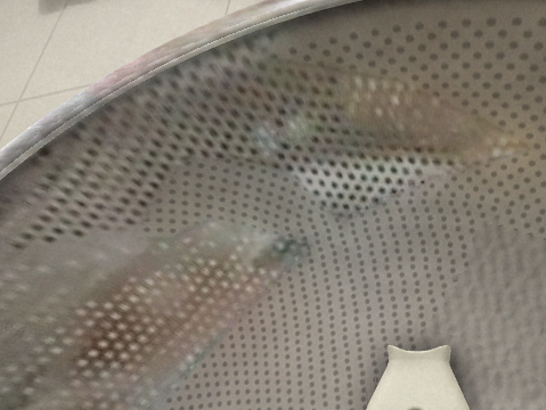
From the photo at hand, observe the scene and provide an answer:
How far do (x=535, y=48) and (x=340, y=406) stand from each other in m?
0.124

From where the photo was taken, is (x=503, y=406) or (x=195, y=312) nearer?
(x=503, y=406)

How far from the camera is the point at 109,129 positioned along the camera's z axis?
12.7 cm

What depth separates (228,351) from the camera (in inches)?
5.97

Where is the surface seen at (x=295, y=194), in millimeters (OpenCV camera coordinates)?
(11, -2, 143)

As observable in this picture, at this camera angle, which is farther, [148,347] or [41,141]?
[148,347]

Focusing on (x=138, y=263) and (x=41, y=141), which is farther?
(x=138, y=263)

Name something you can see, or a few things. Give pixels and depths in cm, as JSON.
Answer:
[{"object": "white plastic housing", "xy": [416, 403], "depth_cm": 9.3}]

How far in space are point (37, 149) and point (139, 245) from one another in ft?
0.138

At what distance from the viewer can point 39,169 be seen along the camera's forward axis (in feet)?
0.421

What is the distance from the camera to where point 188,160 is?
0.137 meters

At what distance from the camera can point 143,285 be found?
0.506 feet

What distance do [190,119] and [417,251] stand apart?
0.088m

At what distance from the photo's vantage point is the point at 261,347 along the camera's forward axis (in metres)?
0.146

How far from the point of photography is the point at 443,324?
0.113 m

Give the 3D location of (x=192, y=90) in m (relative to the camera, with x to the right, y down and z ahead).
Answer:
(-0.019, -0.030, 0.121)

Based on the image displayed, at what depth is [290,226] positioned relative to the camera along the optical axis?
14.9 centimetres

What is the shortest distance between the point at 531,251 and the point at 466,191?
0.031 meters
